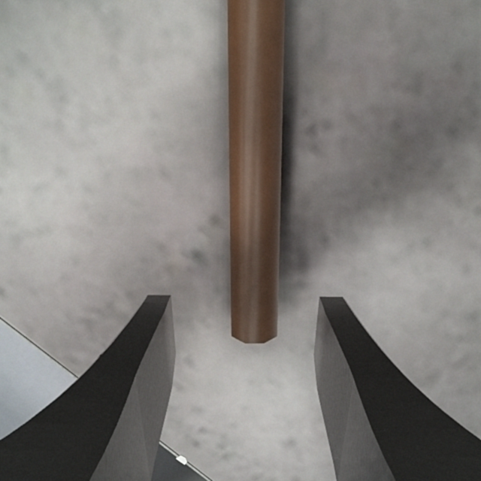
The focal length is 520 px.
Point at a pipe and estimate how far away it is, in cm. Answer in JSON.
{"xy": [264, 114], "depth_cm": 13.1}
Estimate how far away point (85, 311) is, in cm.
16.7
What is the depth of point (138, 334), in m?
0.113
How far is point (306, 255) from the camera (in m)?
0.159
